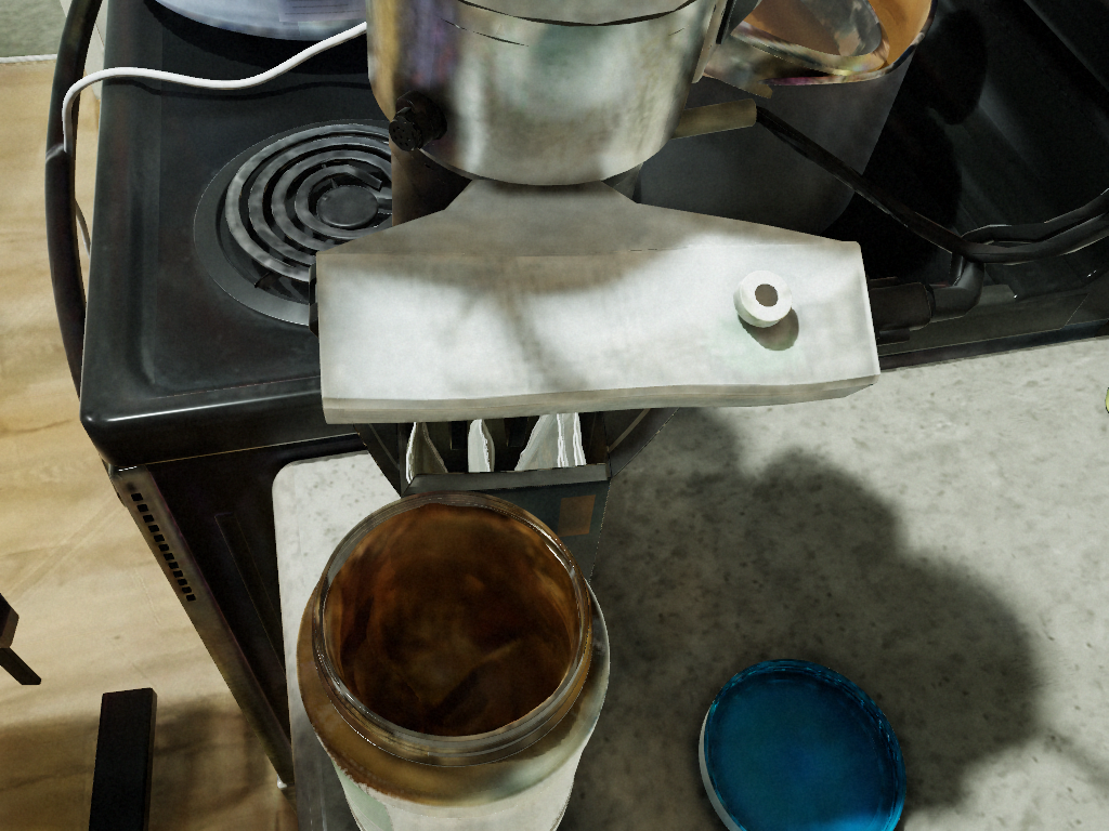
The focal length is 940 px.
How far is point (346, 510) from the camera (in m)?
0.513
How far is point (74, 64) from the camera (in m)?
0.765
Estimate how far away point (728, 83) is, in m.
0.457
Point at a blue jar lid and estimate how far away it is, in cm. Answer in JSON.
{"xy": [781, 755], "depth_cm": 44.8}
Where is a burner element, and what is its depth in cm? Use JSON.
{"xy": [346, 211], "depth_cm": 57.3}
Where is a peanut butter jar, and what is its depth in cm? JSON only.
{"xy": [442, 667], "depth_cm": 38.0}
